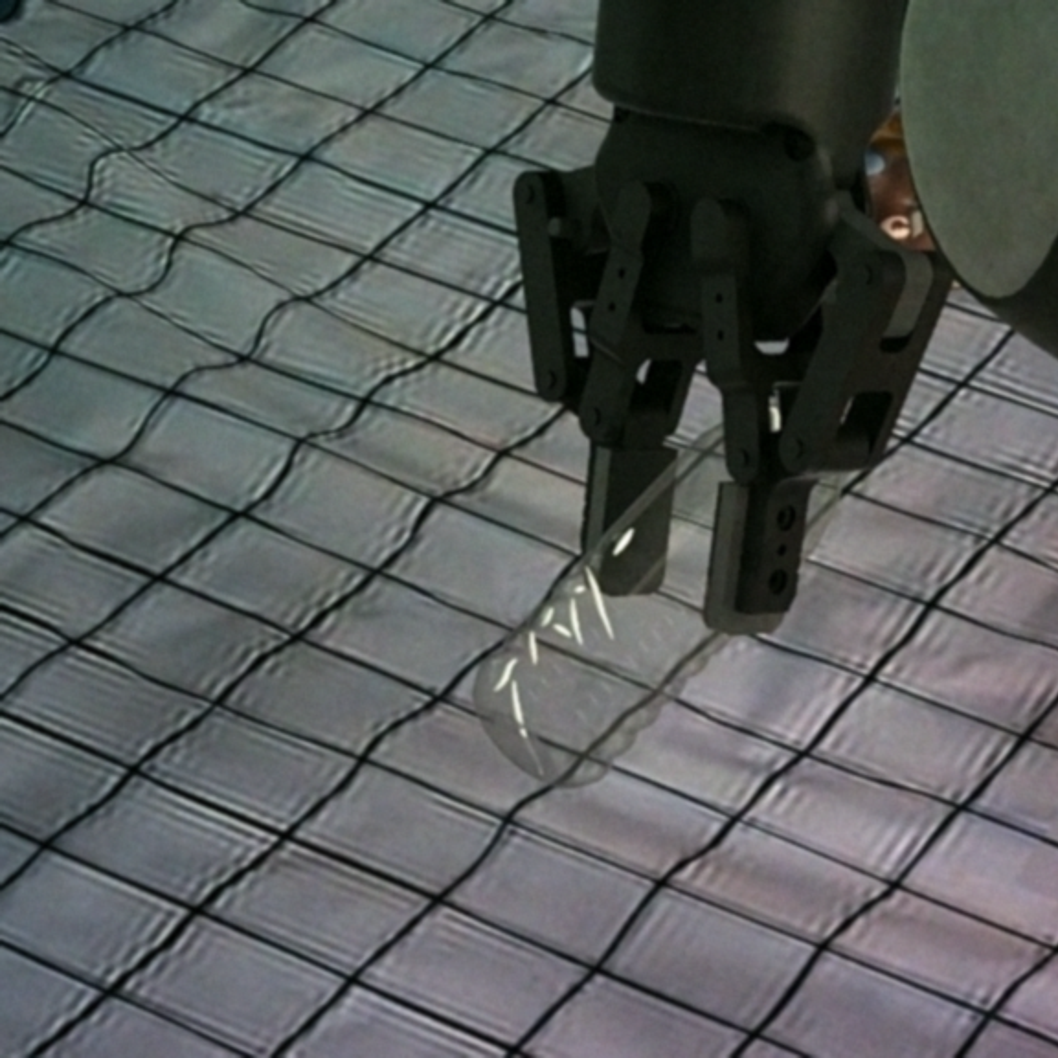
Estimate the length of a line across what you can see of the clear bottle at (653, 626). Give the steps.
Physical span ≈ 4.0 cm
Edges: (581, 558), (701, 670)
Span in the image = √((701 - 581)² + (670 - 558)²) = 164 px
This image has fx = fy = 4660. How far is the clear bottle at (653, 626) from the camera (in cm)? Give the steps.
Distance from the camera = focal length × physical span / span in the image = 4660 × 4.0 / 164 = 113.7 cm
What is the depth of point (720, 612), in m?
1.14
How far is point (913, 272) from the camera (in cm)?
110.0
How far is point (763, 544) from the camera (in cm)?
113.3
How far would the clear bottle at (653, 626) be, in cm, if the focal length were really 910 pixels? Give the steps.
Distance from the camera = focal length × physical span / span in the image = 910 × 4.0 / 164 = 22.2 cm
